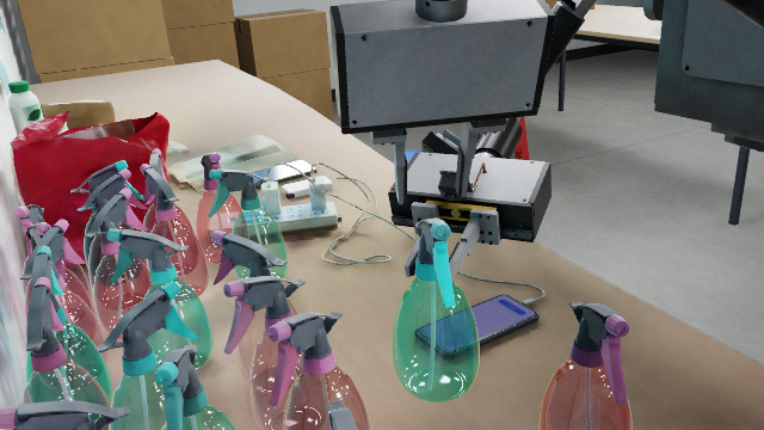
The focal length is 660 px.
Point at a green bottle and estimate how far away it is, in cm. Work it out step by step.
Location: (442, 372)
Opposite edges: (435, 280), (435, 402)
Size in the image = 402 − 280 = 122 px
True size ≈ 11.9 cm
Distance = focal length × true size ÷ size in the image = 660 × 11.9 ÷ 122 = 64.4 cm
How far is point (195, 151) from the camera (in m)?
1.643
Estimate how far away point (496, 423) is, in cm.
71.1
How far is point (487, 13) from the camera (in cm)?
45.7
